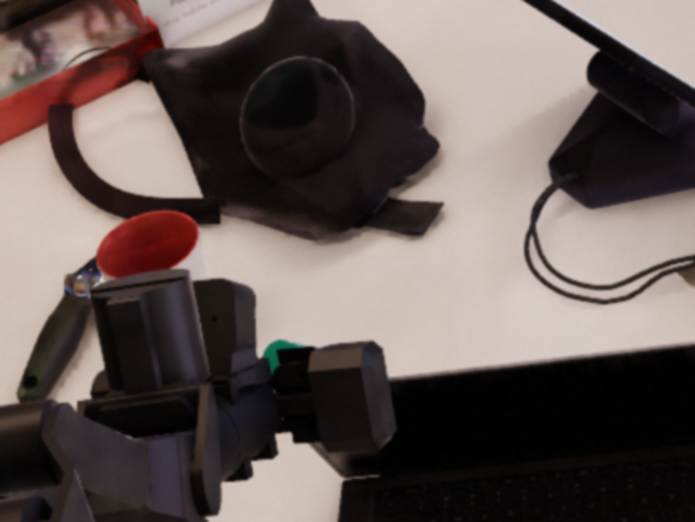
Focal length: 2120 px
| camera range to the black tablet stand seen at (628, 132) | 5.8ft |
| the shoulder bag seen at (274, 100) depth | 6.0ft |
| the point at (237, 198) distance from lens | 6.2ft |
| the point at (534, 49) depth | 6.5ft |
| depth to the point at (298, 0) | 6.7ft |
